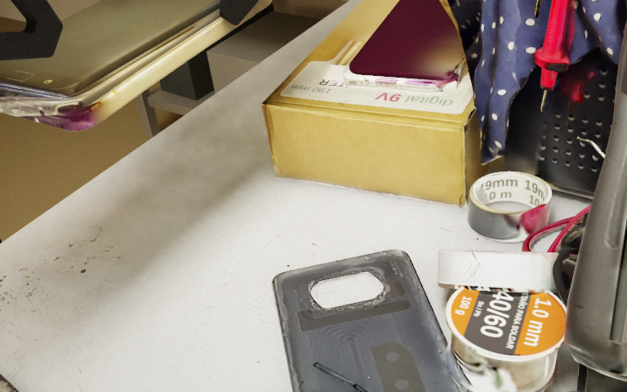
A straight line from the gray phone back cover located at (369, 342) to the thin black strip located at (346, 380) would be 1.1 inches long.
The distance from the white tape roll located at (504, 269) to the red multimeter probe located at (555, 39) is 4.9 inches.
The point at (513, 373) lies at a distance from the point at (358, 126) of about 7.4 inches.
In camera coordinates, the thin black strip located at (346, 380) has a depth of 15.3 inches.
As the crow flies, the point at (48, 118) to the point at (540, 281) is 9.4 inches.
In camera coordinates, the white tape roll located at (504, 269) has a depth of 15.0 inches.
The range from the camera to the red multimeter probe located at (555, 39) is 16.4 inches.
